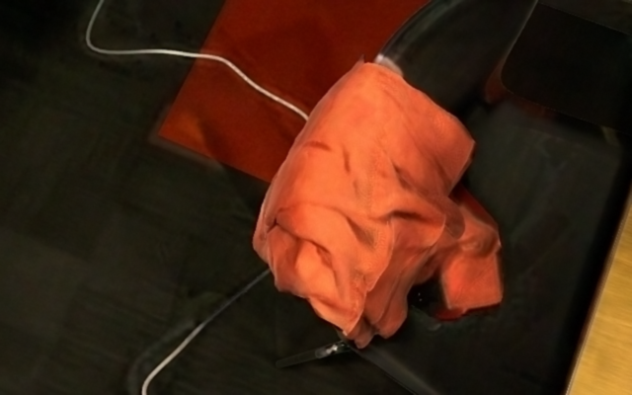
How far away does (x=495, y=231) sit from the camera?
3.465 feet

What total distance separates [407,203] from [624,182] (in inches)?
17.60

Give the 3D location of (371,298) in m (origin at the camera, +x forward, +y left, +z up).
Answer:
(0.797, -0.057, -0.103)

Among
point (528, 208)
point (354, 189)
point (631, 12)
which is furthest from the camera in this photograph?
point (631, 12)

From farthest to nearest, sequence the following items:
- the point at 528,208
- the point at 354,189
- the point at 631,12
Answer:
1. the point at 631,12
2. the point at 528,208
3. the point at 354,189

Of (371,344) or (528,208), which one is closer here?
(371,344)

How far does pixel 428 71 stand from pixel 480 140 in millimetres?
290

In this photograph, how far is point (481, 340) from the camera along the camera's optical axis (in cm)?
103.5

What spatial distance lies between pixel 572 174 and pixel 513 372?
11.27 inches

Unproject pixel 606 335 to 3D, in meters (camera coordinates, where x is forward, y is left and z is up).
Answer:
(0.766, -0.284, -0.134)

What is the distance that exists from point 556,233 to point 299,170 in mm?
489

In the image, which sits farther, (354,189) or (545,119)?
(545,119)

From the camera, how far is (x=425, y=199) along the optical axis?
791 mm

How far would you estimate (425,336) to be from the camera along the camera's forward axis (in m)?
1.037

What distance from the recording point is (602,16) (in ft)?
5.342

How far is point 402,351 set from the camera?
3.362ft

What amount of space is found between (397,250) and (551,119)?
1.412 ft

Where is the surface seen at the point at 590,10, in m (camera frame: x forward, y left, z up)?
(1.627, -0.568, 0.388)

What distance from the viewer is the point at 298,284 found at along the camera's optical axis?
0.728m

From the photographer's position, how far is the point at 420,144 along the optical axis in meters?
0.794

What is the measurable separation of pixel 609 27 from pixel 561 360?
0.905 m

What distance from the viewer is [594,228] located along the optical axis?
3.499ft
